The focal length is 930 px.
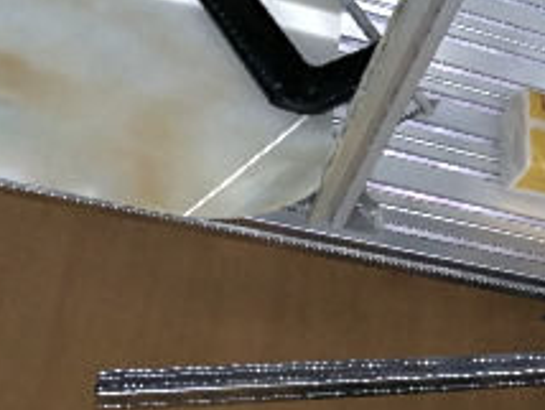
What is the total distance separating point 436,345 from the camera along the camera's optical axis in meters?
1.59

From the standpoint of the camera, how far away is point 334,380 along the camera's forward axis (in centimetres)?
75.6

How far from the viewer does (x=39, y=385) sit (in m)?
1.41

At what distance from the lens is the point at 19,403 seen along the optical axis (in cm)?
139.4

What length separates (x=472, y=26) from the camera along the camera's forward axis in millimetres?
943

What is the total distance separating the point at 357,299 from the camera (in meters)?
1.61

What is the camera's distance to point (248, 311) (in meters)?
1.55

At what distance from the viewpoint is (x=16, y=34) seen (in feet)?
2.63

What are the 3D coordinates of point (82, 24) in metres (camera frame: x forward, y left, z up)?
(0.825, 0.157, 0.152)

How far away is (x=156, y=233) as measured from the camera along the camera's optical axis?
1.59 meters

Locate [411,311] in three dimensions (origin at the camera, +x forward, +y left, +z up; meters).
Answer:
(1.618, -0.243, -0.188)

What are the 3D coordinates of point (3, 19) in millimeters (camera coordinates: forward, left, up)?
(808, 216, 151)
